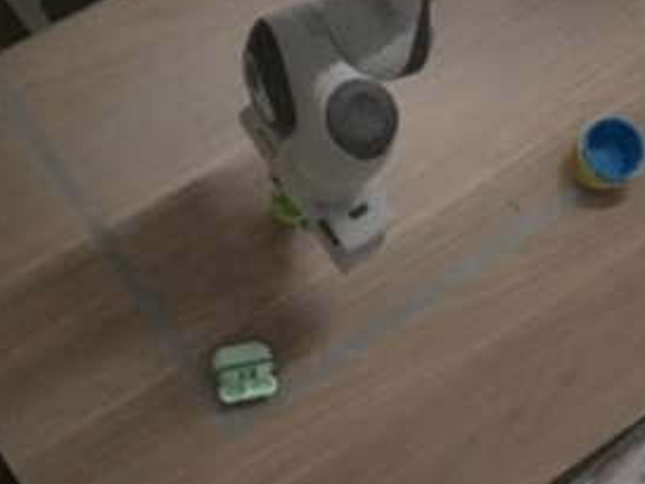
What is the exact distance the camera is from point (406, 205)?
1617 millimetres

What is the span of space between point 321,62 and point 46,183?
0.394m

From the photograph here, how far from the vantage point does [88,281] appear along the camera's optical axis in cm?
151.4

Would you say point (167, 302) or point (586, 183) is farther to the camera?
point (586, 183)

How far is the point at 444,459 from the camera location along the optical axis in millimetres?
1558

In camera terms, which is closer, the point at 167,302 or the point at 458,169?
the point at 167,302

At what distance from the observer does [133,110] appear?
157.0cm

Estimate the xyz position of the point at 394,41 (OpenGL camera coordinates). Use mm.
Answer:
(67, 184, -1325)

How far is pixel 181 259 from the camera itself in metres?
1.543

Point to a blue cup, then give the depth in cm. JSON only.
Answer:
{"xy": [612, 136], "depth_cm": 168.0}

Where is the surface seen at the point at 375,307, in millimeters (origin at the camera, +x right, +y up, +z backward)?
(59, -72, -1580)

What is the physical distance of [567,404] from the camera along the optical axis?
160.5 centimetres

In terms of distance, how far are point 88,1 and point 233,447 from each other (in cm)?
67.3

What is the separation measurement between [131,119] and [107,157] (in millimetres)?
51

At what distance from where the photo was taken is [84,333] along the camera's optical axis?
1500 mm

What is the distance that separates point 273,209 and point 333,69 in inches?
12.46

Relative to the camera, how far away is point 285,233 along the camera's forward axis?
1576mm
